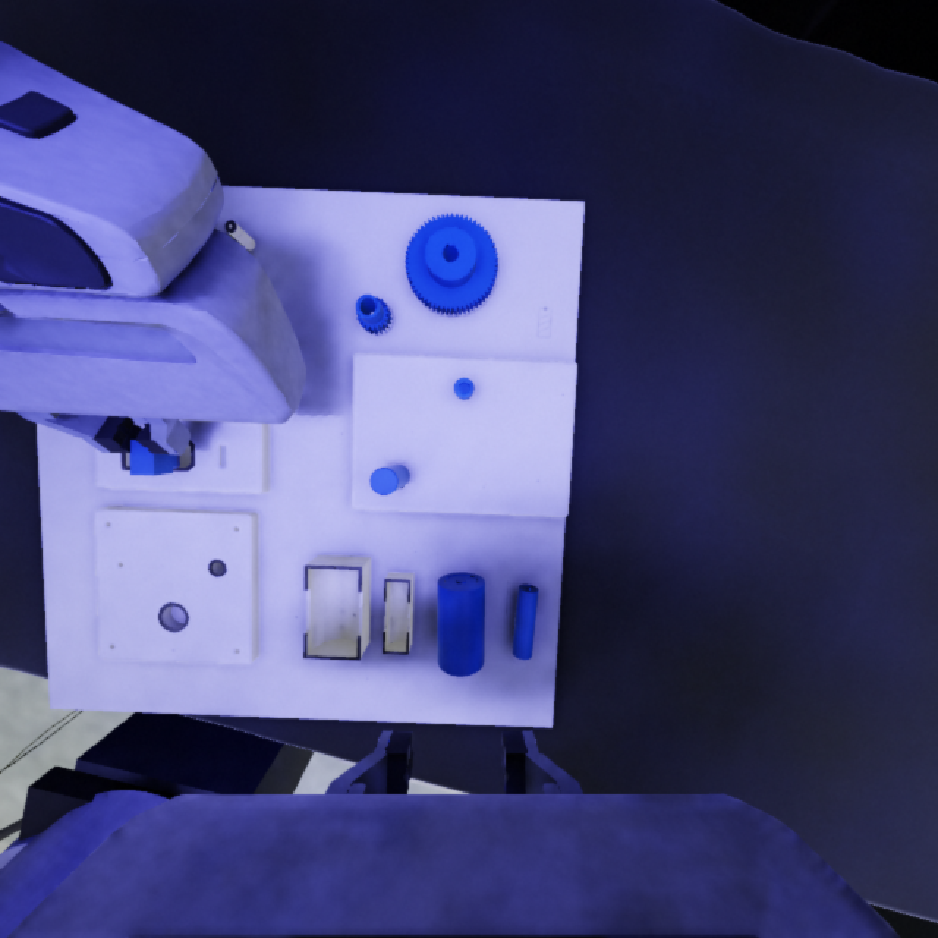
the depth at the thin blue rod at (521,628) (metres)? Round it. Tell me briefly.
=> The depth is 0.23 m.
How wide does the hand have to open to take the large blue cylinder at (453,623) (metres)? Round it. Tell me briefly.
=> That'd be about 0.03 m.
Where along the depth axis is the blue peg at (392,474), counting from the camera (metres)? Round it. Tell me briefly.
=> Estimated at 0.19 m.
